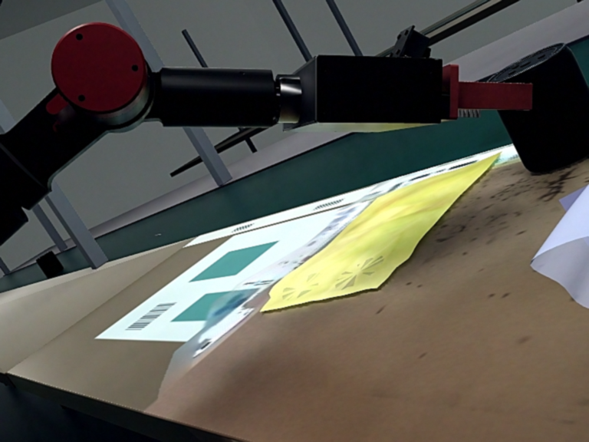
> From the viewpoint of this shot, is the spot at pixel [429, 51] under 200 millimetres away?
No.
> From the viewpoint of this shot, is the yellow sheet seen at [389, 220] under 300 millimetres away?
No.
> From the viewpoint of this shot, is the spot at pixel [289, 179] under 600 millimetres away?
No.
> From the viewpoint of this shot, is the spot at pixel [570, 142] under 300 millimetres away?
No.
> From the viewpoint of this shot, is the spot at pixel [238, 212] under 3000 millimetres away?
Yes.
> From the viewpoint of this shot, is the spot at pixel [132, 51] under 500 millimetres away?
Yes.
> Which is farther out, the spot at pixel [520, 84] or the spot at pixel [298, 195]?
spot at pixel [298, 195]
> How much distance lies between the yellow sheet seen at [389, 220] and the spot at pixel [289, 179], point to point? Answer in mm. Leave out the unit.
710
